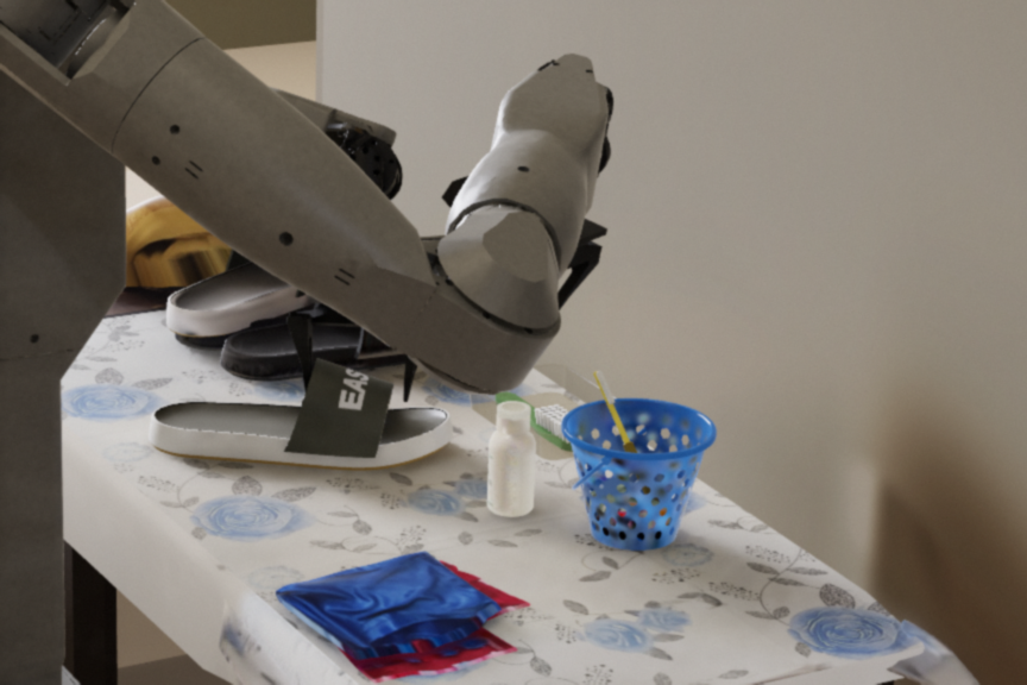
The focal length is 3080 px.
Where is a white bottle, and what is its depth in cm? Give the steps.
Pixel: (512, 470)
Endpoints: (510, 517), (512, 435)
Size in the image = sqrt((512 - 510)^2 + (517 - 435)^2) = 82 px
Physical size: about 7.8 cm
Distance = focal length * physical size / size in the image = 3080 * 7.8 / 82 = 293.0 cm
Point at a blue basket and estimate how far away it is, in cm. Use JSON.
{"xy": [665, 470], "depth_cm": 273.1}
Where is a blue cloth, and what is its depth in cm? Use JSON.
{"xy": [427, 613], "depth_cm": 259.3}
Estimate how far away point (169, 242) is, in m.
3.32
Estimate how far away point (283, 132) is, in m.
2.28
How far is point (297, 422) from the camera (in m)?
2.91
